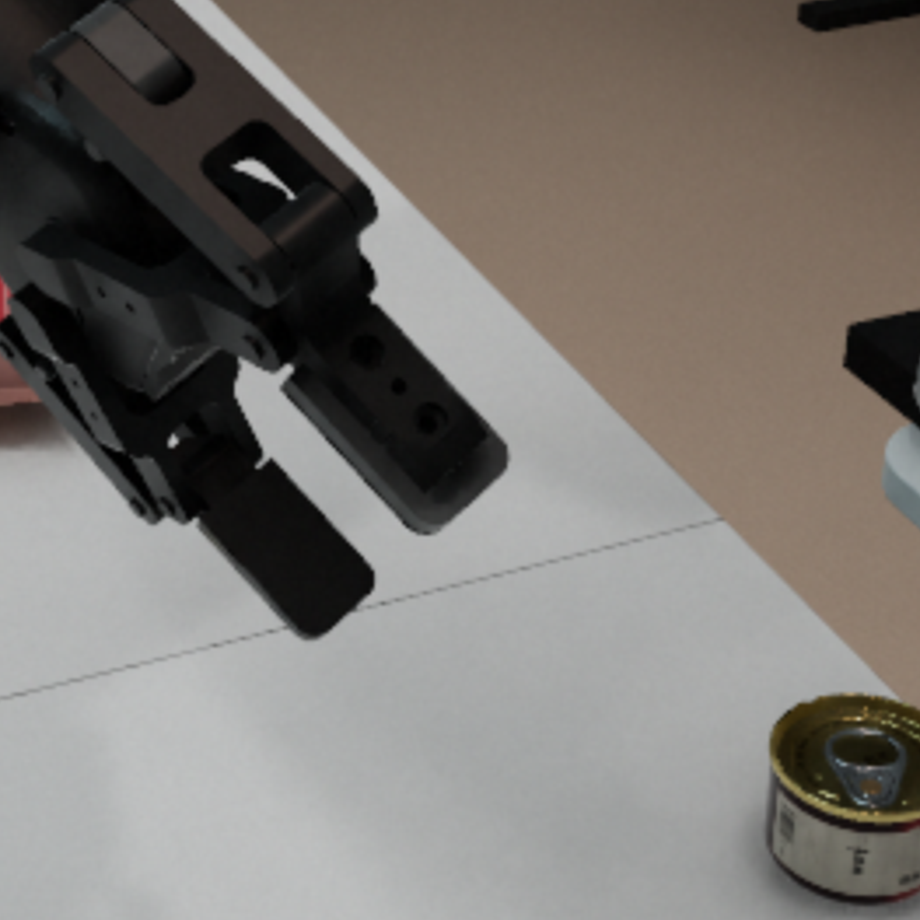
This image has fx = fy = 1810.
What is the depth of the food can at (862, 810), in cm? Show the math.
Actual size ≈ 6.2 cm
Endpoints: (855, 905), (872, 696)
Apparent size = √((872 − 855)² + (905 − 696)²) = 210 px
Depth = focal length × actual size ÷ apparent size = 1810 × 6.2 ÷ 210 = 53.4 cm
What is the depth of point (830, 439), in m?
2.157
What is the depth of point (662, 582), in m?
0.647
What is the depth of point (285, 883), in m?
0.534
